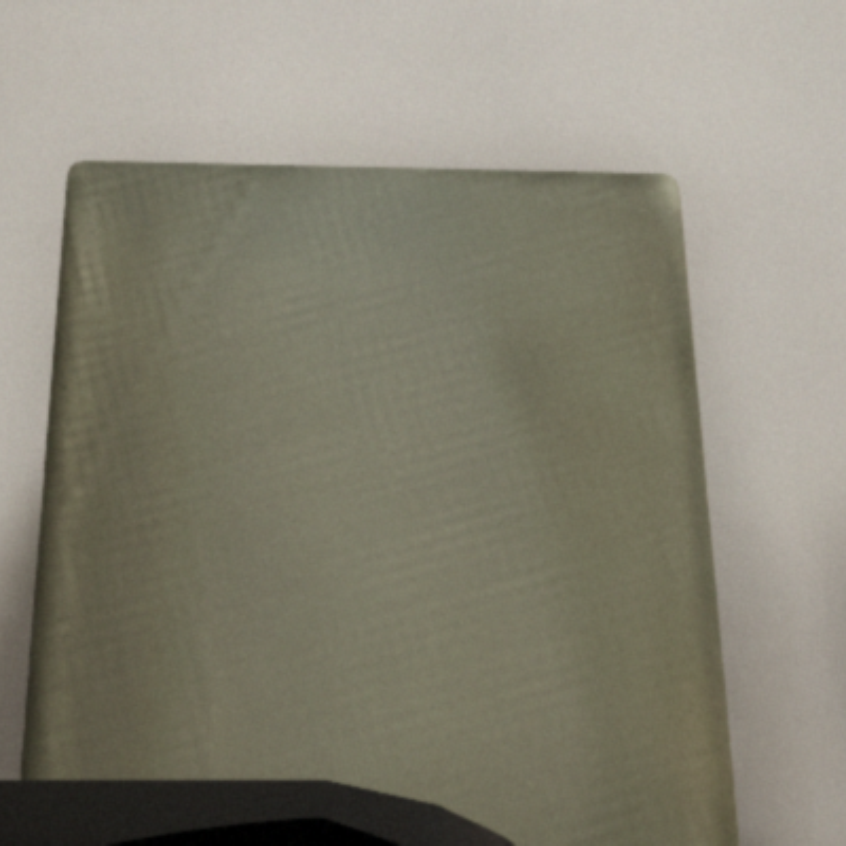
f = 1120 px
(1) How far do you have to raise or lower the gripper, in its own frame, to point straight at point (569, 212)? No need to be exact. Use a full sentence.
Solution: The up/down offset of point (569, 212) from the tool axis, in the end effector's frame, is 0.03 metres up.
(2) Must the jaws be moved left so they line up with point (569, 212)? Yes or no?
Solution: No.
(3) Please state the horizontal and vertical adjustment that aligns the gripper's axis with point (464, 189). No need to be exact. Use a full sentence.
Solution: To center point (464, 189) on the tool axis, the gripper moves 0.01 metres right and 0.03 metres up.
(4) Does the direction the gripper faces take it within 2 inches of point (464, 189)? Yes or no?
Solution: Yes.
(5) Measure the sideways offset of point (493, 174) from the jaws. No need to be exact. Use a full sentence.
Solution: The lateral move that lines the hand up with point (493, 174) is 0.01 metres right.
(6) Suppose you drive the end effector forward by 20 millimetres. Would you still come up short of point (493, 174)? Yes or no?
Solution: No.
